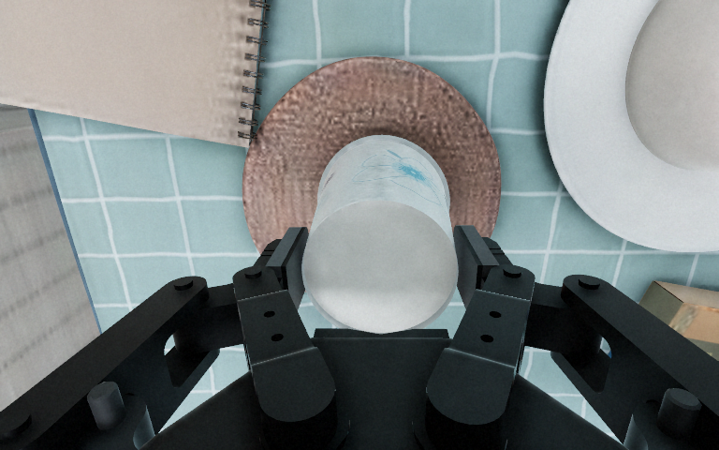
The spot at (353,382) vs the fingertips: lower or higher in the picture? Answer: Lower.
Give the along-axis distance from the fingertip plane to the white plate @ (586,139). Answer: 8.1cm.
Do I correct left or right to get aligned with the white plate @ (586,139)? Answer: Right.
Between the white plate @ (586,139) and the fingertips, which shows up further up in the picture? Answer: The white plate @ (586,139).
